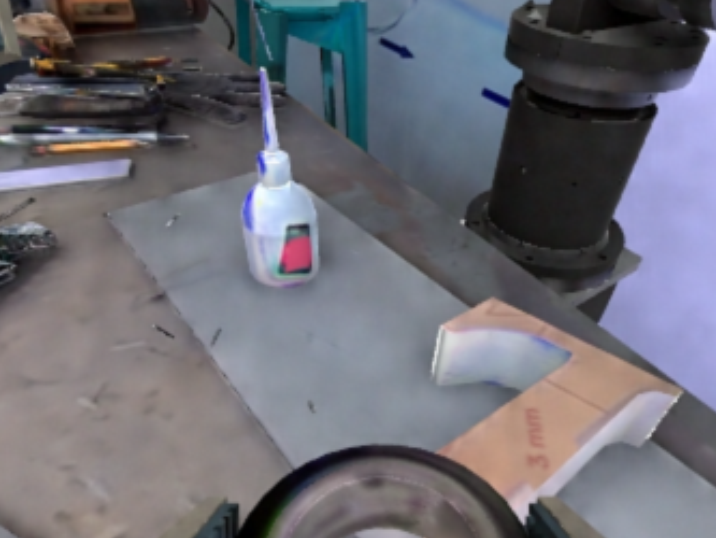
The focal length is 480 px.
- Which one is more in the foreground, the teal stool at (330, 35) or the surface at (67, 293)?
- The surface at (67, 293).
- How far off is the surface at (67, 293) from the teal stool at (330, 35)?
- Roughly 1191mm.
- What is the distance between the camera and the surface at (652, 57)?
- Roughly 283mm.
